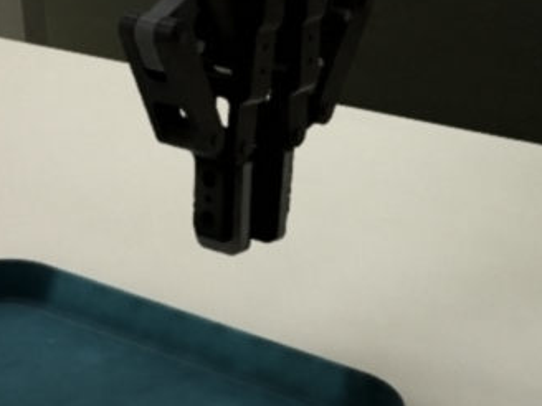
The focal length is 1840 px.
Does the surface at (88,317) fall at a range of less than 100cm from the camera? True or false?
True.
What is the depth value of the surface at (354,372)? Report lengths in centimetres. A rough figure will do.
That's 70cm.
depth from camera for the surface at (209,363)
Report lengths in centimetres. A rough figure will do.
It's roughly 74cm from the lens.
What's the as-the-crow-flies distance from the surface at (164,141) to the surface at (251,208)? Report lengths in centimetres. A rough figure will do.
Around 5cm, point to point.
Please give distance of the surface at (235,217) from the surface at (93,317). Report lengths in centimetres. A rough figure will do.
I'd say 11cm.
how far away is the surface at (251,208) from the camera in this shot
Report lengths in centimetres. A rough figure will do.
Close to 71cm.
